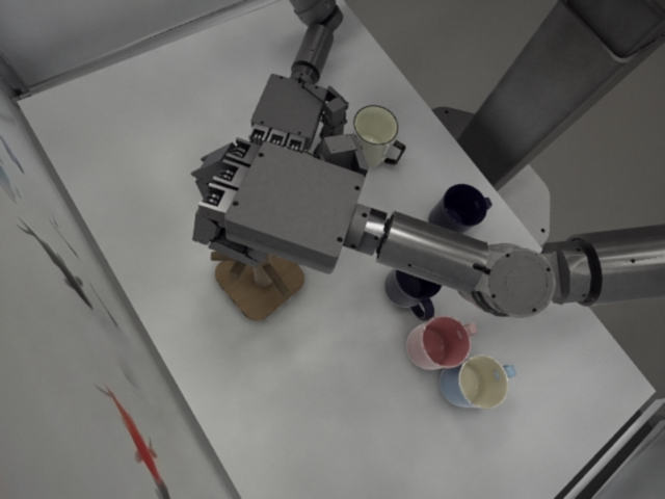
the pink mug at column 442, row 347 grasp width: 0.100 m.
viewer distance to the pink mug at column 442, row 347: 0.771 m.
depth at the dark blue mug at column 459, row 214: 0.854 m.
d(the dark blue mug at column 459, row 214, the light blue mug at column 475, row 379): 0.309 m.
